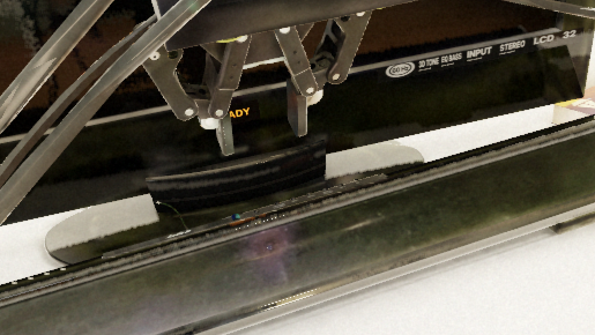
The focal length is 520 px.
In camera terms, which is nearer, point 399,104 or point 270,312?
point 270,312

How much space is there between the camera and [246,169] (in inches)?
19.72

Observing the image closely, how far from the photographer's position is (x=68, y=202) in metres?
0.492

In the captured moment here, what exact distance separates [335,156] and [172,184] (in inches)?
7.54

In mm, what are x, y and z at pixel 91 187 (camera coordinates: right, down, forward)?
(-197, 19, 490)

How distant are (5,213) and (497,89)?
52.3 centimetres

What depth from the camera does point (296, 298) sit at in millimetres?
367

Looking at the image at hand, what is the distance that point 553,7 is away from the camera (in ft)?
0.634

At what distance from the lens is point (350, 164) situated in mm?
571

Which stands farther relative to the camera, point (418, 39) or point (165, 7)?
point (418, 39)

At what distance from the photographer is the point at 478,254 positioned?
1.425ft

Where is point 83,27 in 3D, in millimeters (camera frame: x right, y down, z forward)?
(-55, -36, 131)

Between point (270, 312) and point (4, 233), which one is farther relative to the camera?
point (4, 233)

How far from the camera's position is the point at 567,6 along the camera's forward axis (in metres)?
0.193

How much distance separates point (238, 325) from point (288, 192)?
0.194 m

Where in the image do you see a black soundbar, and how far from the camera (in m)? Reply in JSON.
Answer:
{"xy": [557, 194], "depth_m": 0.418}

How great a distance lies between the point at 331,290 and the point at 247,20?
242 millimetres

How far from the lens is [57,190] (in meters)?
0.483
